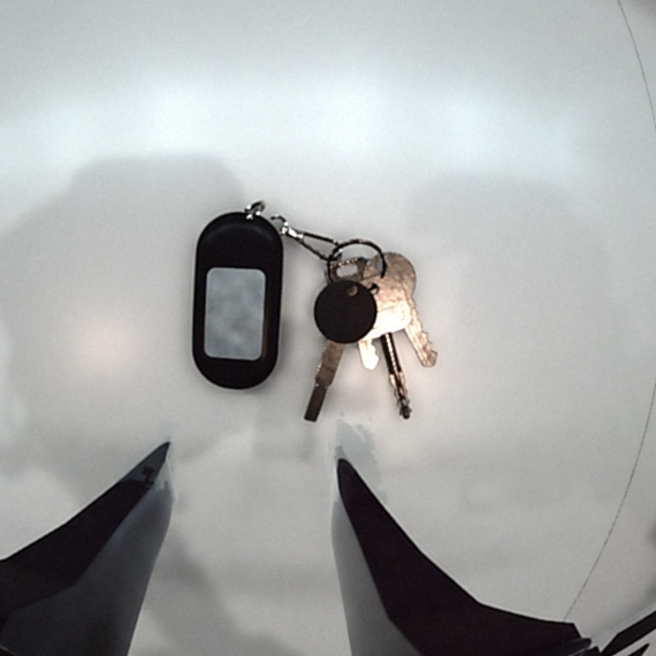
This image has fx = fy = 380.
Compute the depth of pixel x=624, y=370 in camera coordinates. about 18.2 centimeters
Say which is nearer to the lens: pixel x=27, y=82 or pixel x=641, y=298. pixel x=27, y=82
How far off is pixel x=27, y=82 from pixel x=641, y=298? about 38.1 centimeters
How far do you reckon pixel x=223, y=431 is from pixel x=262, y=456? about 2.1 centimeters
